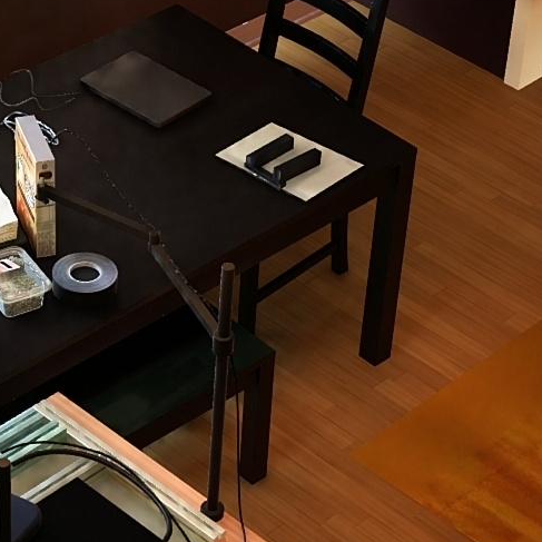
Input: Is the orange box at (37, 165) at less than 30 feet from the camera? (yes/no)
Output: yes
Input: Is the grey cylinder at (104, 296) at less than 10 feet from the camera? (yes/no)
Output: no
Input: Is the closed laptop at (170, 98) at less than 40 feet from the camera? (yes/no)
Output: yes
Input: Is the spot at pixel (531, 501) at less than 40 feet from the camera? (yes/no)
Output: yes
